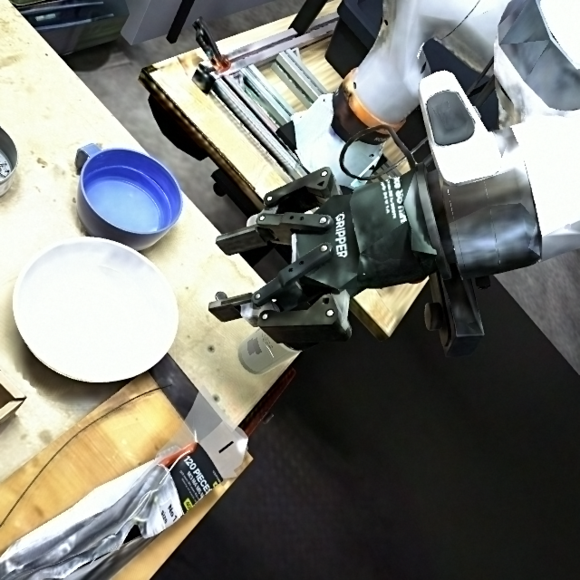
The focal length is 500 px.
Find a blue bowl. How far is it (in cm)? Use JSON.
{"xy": [140, 215], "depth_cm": 57.3}
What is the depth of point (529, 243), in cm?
28.9
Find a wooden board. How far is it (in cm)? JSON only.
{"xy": [145, 415], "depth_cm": 46.4}
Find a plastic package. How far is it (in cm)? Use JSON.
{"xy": [50, 548], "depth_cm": 37.5}
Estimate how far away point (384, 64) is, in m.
0.725
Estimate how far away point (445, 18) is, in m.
0.647
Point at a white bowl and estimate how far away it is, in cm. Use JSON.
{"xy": [79, 307], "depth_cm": 49.1}
